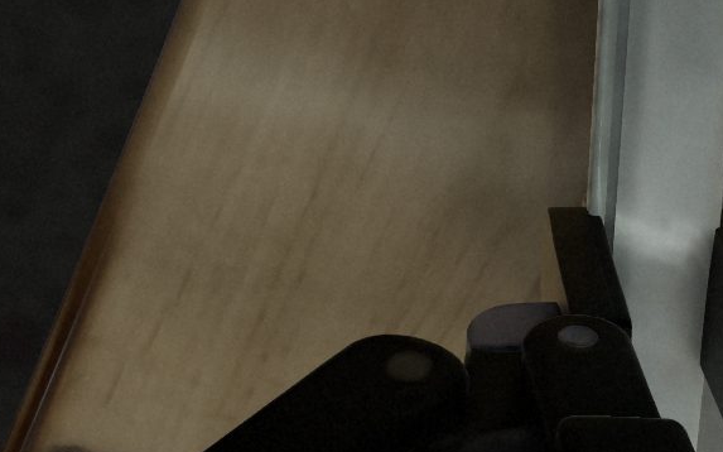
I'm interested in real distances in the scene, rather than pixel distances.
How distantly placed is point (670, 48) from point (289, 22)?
0.129 m

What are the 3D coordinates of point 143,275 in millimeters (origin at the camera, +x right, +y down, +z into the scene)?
(-53, 12, 288)

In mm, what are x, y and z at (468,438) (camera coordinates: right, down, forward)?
(11, 21, 117)

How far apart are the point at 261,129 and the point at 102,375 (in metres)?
0.079

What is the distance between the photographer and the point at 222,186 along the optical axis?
0.277m

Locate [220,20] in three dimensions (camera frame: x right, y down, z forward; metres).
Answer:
(-0.032, -0.046, 0.260)

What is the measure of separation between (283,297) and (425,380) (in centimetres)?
17.5

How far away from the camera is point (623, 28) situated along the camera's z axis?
145 millimetres

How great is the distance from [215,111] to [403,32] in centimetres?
4.8

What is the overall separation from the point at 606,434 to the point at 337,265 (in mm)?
188

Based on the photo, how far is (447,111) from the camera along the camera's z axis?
0.871 feet

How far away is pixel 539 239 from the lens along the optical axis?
0.911ft

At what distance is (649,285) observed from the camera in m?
0.158

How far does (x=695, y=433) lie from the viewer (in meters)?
0.167

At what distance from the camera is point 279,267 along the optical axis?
285 mm

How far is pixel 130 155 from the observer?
0.905ft

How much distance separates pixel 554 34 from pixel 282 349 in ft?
0.344

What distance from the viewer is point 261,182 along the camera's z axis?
0.904ft
